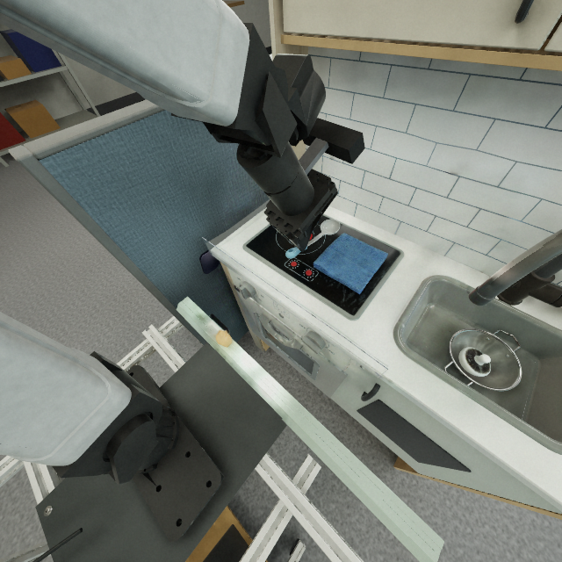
the blue cloth at <351, 262> depth from viewpoint: 0.435m
camera-to-point <412, 53> distance: 0.249m
estimated depth of the silver pan at <506, 371>: 0.363m
the oven knob at <309, 341> camera range: 0.419m
the toy oven door at <296, 356> distance from lens: 0.643m
measured depth of point <204, 421>: 0.303m
